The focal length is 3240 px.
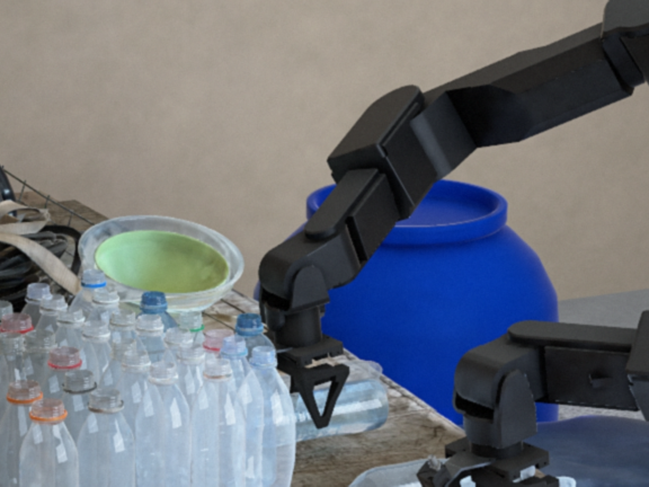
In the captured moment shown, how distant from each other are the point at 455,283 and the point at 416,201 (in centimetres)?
122.0

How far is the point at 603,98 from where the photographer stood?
12.765ft

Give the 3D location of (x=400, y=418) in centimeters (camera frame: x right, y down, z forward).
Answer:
(9.3, 21.4, 395.6)

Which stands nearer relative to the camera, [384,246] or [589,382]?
[589,382]

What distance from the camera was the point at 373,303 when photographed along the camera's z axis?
5106 millimetres

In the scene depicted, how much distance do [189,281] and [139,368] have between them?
64.9 cm

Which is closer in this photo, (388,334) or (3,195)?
(3,195)

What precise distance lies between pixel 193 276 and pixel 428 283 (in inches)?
42.37

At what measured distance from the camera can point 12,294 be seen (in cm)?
391.5

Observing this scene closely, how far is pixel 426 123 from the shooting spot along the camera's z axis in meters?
3.970

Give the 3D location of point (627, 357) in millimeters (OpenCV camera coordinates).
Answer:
(317, 120, 3393)

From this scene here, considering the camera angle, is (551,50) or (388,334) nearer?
(551,50)

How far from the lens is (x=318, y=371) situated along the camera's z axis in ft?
12.401

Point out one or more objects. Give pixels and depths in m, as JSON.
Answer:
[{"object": "standing bottle", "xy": [162, 468], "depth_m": 3.408}]

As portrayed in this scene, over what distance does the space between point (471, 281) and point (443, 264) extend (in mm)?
52

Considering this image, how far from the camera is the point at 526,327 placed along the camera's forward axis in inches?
136.42

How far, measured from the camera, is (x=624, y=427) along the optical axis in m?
4.974

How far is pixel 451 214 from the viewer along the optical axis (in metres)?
5.327
